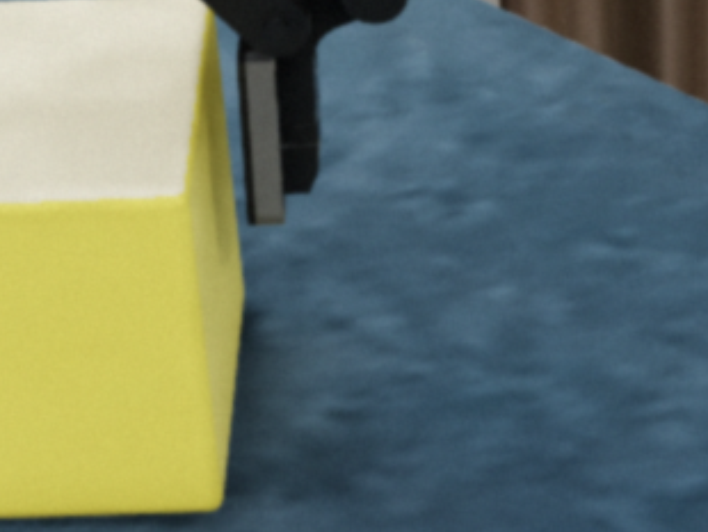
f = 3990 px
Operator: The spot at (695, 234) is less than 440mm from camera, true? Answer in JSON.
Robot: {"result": false}
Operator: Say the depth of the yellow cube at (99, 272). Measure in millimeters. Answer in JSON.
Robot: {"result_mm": 718}
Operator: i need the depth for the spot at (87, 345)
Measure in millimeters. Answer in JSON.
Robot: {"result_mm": 728}
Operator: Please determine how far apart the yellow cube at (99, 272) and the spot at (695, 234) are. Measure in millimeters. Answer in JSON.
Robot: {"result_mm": 151}
